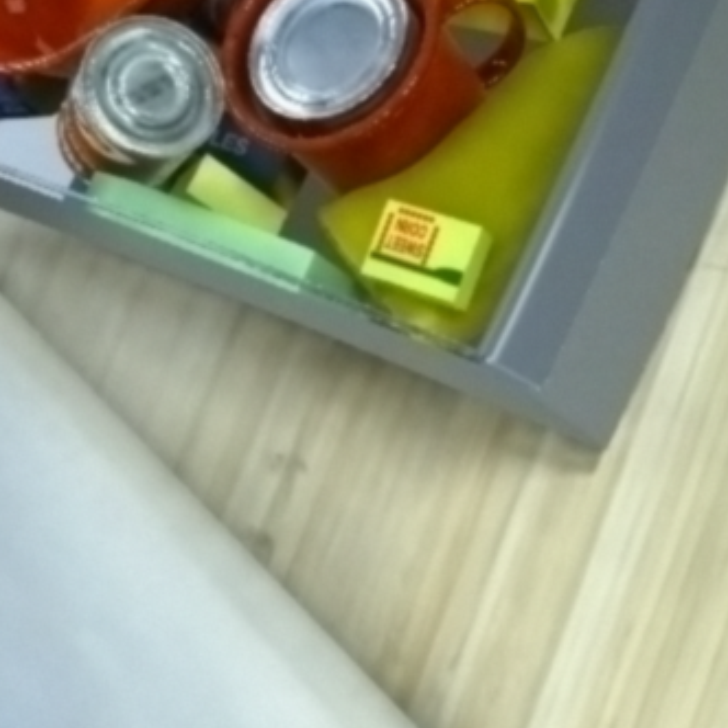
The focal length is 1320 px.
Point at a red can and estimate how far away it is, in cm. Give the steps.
Pixel: (143, 119)
Opposite edges: (77, 78), (208, 138)
Span in the image = sqrt((208 - 77)^2 + (138 - 78)^2) = 144 px
Actual span: about 5.1 cm
Distance from the camera = focal length * actual span / span in the image = 1320 * 5.1 / 144 = 46.7 cm
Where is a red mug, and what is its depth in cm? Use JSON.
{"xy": [439, 71], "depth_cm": 50.1}
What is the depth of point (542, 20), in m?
0.540
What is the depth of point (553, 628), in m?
0.490
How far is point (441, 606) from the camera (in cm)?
50.7
